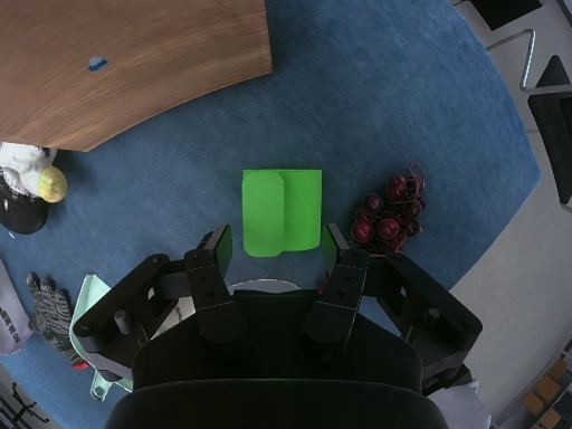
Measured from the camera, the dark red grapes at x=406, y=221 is 0.207 meters away.
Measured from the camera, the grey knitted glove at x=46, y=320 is 0.220 meters away.
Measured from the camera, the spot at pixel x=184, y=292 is 0.107 meters away.
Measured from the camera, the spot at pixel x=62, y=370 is 0.255 meters away.
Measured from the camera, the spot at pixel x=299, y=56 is 0.198 meters away.
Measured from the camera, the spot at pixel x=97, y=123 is 0.161 meters away.
